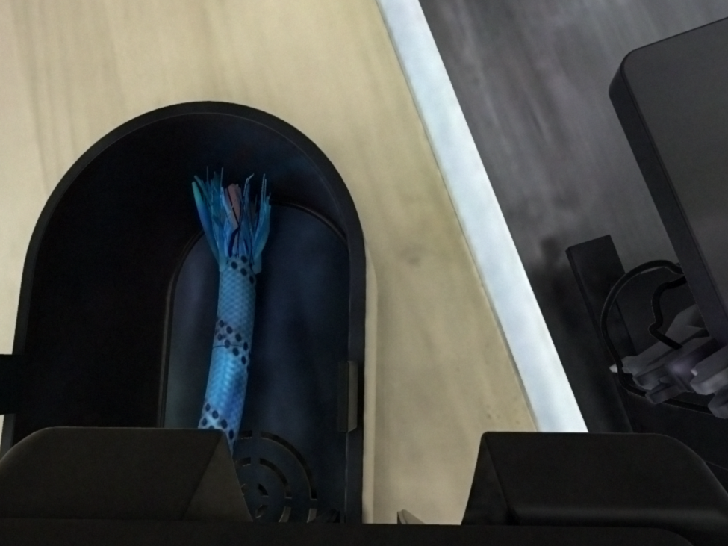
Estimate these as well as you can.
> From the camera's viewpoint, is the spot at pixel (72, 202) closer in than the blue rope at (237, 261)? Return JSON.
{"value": true}
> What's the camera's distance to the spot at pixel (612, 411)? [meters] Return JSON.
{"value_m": 0.947}
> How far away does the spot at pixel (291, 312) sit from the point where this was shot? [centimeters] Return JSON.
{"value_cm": 19.0}
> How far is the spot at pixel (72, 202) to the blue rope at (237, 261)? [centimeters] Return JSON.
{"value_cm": 5.1}
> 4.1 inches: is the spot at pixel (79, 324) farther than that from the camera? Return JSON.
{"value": true}
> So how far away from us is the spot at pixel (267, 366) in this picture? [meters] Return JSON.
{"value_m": 0.188}
